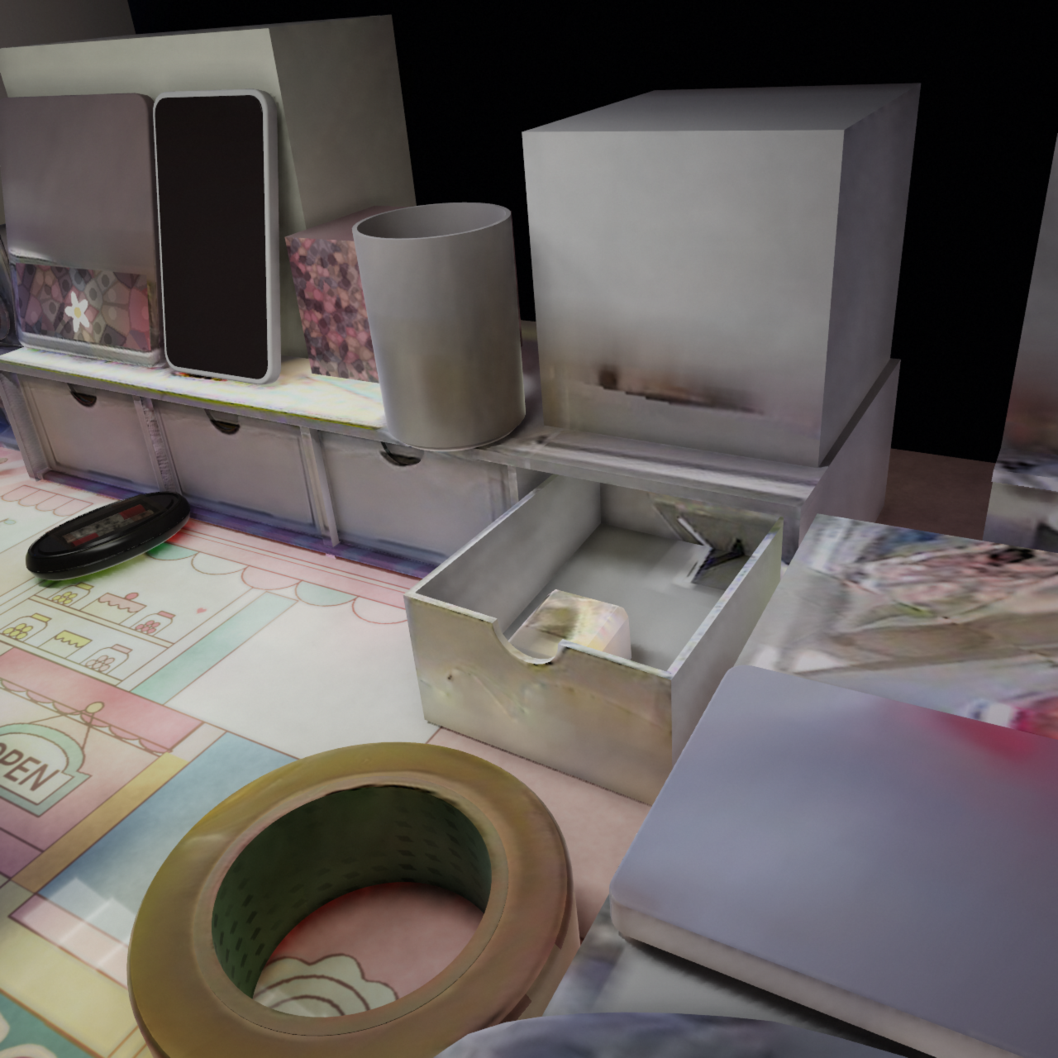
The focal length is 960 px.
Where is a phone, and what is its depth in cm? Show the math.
Position in the image: (232, 250)
Edge pixels: (214, 90), (224, 379)
Apparent span = √((224 − 214)² + (379 − 90)²) = 289 px
Physical span ≈ 13.9 cm
Distance from the camera = focal length × physical span ÷ apparent span = 960 × 13.9 ÷ 289 = 46.2 cm
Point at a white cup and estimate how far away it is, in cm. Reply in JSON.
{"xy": [437, 271], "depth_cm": 36.5}
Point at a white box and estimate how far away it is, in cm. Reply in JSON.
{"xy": [717, 259], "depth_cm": 35.0}
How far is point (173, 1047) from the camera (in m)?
0.221
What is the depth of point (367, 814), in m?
0.294
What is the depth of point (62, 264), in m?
0.549
